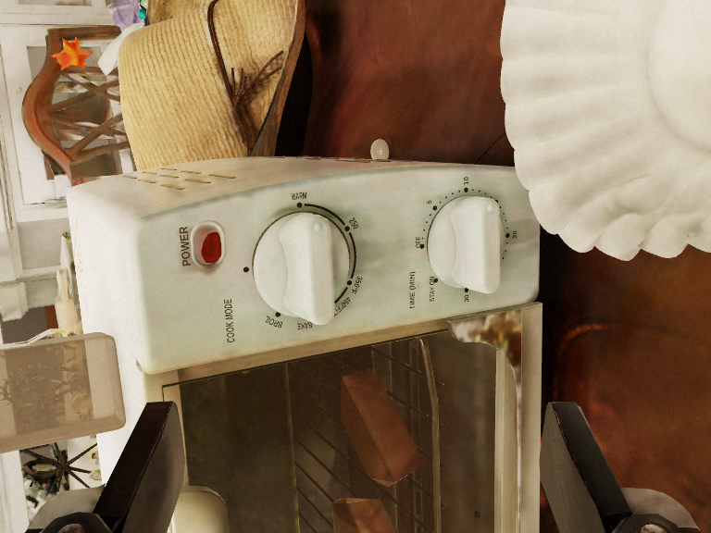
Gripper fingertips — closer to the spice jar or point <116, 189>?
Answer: the spice jar
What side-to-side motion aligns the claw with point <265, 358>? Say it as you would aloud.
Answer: thirty-seven millimetres left
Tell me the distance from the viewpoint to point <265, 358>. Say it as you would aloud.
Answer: two hundred seventy-two millimetres
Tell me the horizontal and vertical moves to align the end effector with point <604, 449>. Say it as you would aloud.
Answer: one hundred sixteen millimetres right; one hundred nine millimetres down
